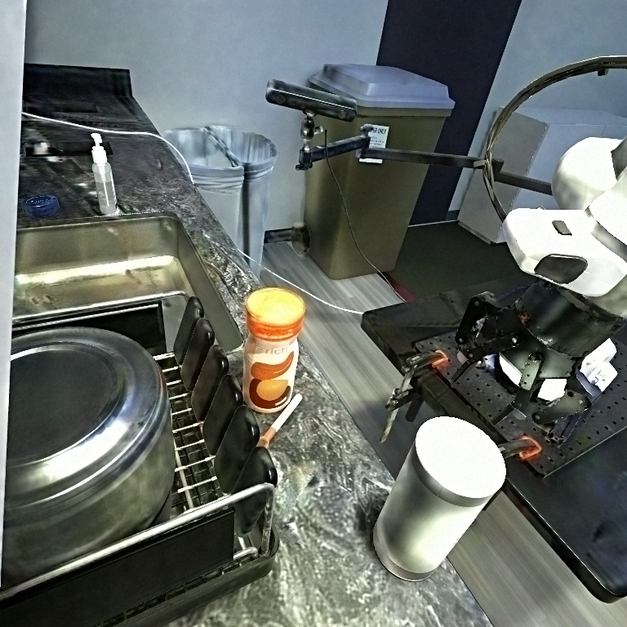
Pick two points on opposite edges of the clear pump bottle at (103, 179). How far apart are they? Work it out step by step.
True size ≈ 17.3 cm
Opposite edges: (95, 133), (109, 213)
Size in pixels = √((109 − 95)² + (213 − 133)²) = 81 px
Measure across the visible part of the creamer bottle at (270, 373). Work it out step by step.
True size ≈ 6.9 cm
Opposite edges: (243, 371), (294, 376)
Size in pixels = √((294 − 243)² + (376 − 371)²) = 51 px
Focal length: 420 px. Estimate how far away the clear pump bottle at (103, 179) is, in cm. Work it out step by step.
Distance = focal length × true size ÷ size in pixels = 420 × 17.3 ÷ 81 = 89.7 cm
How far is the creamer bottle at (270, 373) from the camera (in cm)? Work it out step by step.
Distance = focal length × true size ÷ size in pixels = 420 × 6.9 ÷ 51 = 56.8 cm
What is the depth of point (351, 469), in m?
0.54
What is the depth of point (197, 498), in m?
0.47
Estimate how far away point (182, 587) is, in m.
0.40
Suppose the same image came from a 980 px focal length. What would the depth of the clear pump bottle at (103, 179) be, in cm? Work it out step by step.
Distance = focal length × true size ÷ size in pixels = 980 × 17.3 ÷ 81 = 209.3 cm
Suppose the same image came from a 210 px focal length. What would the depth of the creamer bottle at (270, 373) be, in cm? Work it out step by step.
Distance = focal length × true size ÷ size in pixels = 210 × 6.9 ÷ 51 = 28.4 cm
